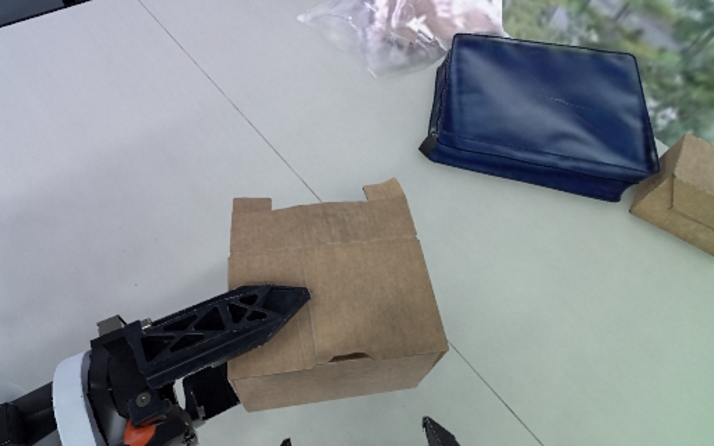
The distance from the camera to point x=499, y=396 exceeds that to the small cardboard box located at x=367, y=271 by 0.129m.
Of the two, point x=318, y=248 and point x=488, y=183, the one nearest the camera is point x=318, y=248.
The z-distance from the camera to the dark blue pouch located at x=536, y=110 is 0.458m.
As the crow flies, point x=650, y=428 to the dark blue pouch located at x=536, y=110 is 0.309m.
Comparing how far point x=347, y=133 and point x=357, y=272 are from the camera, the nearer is point x=357, y=272.
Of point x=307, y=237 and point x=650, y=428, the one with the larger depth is point x=650, y=428.
